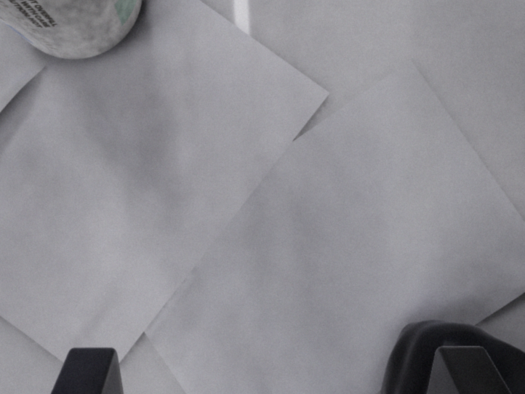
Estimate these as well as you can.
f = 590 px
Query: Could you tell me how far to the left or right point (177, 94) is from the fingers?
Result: Left: 3.6 cm
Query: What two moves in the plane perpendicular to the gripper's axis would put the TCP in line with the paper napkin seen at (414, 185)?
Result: Right: 6.9 cm / down: 2.7 cm
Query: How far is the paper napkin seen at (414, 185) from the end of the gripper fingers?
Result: Approx. 18.3 cm
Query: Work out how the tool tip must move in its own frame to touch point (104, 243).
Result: Left: 6.8 cm / down: 5.0 cm / forward: 15.6 cm
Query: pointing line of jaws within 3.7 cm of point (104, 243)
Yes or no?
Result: No
